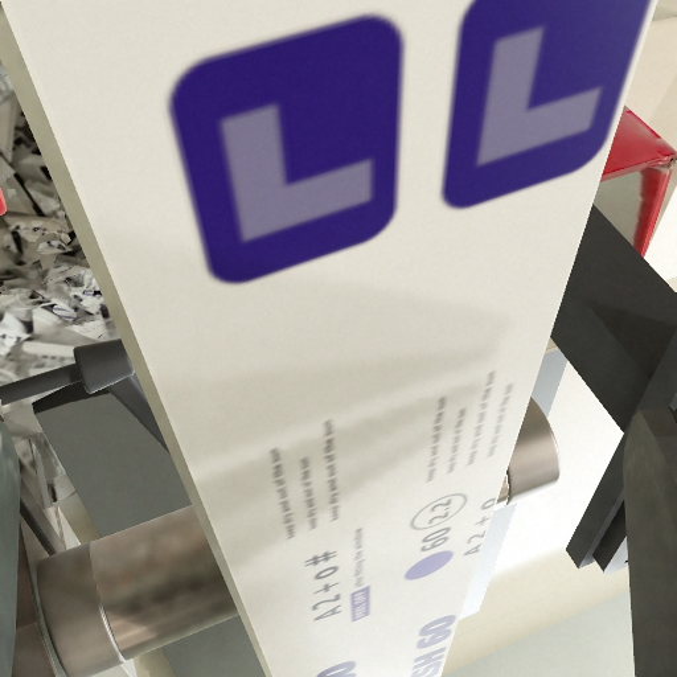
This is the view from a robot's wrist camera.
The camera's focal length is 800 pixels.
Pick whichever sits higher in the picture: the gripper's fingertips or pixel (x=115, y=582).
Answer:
the gripper's fingertips
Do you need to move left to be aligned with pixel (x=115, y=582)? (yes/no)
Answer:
yes
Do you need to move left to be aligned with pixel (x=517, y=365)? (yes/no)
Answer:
no
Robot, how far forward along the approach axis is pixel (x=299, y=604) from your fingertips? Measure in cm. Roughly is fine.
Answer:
about 2 centimeters
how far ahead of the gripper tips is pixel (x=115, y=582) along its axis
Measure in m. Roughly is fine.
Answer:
about 0.05 meters
